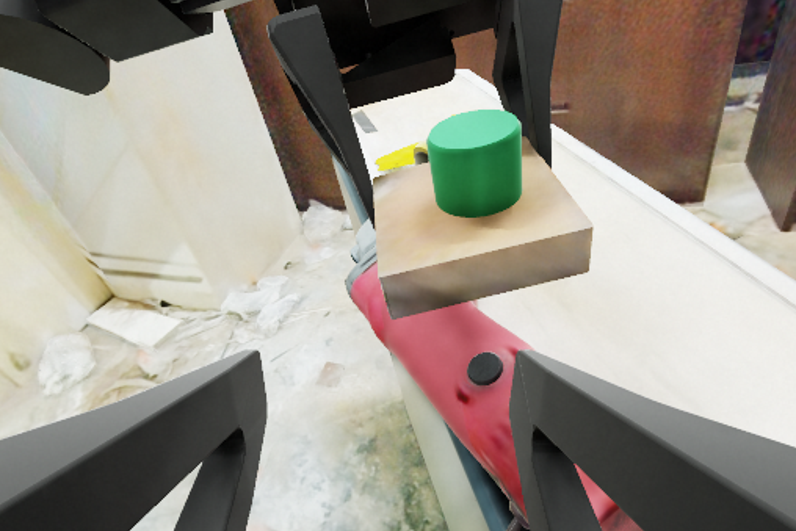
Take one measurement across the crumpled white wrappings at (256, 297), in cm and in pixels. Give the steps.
Real size ≈ 23.4 cm
Endpoints: (224, 314), (289, 281)
Size in pixels = sqrt((289 - 224)^2 + (314 - 281)^2) = 73 px
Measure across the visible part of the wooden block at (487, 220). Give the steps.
Real size ≈ 6.6 cm
Endpoints: (376, 249), (574, 199)
Size in pixels = sqrt((574 - 376)^2 + (249 - 199)^2) = 204 px
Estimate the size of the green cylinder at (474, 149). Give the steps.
Real size ≈ 3.6 cm
Endpoints: (473, 109), (476, 217)
Size in pixels = sqrt((476 - 473)^2 + (217 - 109)^2) = 108 px
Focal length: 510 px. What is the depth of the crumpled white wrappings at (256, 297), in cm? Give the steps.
Distance = focal length * real size / size in pixels = 510 * 23.4 / 73 = 163.5 cm
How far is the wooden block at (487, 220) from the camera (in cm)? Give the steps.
Distance = focal length * real size / size in pixels = 510 * 6.6 / 204 = 16.5 cm
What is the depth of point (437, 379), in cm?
25.5
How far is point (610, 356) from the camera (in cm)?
30.4
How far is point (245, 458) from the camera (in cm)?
8.0
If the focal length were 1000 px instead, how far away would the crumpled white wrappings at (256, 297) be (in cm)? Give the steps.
Distance = focal length * real size / size in pixels = 1000 * 23.4 / 73 = 320.5 cm
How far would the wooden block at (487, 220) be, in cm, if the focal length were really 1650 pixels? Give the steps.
Distance = focal length * real size / size in pixels = 1650 * 6.6 / 204 = 53.4 cm
